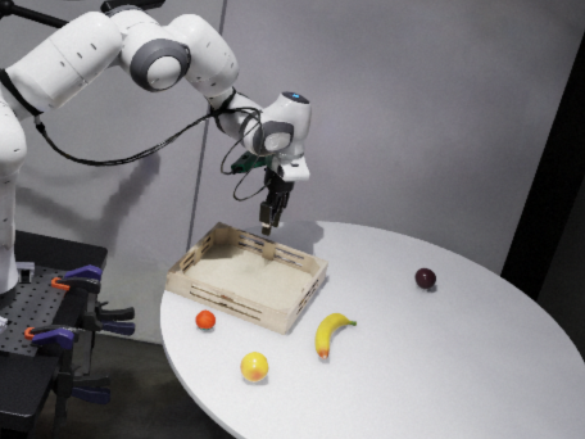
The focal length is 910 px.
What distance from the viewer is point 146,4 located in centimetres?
207.2

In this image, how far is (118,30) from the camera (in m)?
1.689

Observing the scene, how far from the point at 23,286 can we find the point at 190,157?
0.934 m

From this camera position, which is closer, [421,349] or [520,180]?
[421,349]

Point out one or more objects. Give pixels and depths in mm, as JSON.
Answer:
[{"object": "yellow round fruit", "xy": [252, 362], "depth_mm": 1848}, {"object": "yellow banana", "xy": [320, 343], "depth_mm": 1982}, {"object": "wooden tray", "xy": [205, 267], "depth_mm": 2202}]

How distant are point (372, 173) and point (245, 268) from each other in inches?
26.61

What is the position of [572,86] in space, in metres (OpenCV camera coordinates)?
(0.790, -0.374, 2.592)

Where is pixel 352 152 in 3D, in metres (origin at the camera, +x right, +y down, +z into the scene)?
(0.177, -0.200, 2.714)

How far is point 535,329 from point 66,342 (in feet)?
3.778

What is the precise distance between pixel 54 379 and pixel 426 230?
1420mm

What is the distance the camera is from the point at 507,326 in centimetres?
223.8

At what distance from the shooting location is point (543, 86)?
2.592 meters

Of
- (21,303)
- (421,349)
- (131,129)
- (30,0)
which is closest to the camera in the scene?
(21,303)

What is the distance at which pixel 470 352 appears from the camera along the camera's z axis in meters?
2.114

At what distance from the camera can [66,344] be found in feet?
5.706

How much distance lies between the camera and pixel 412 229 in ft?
9.287

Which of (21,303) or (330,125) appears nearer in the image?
(21,303)

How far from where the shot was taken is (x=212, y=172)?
276.6 cm
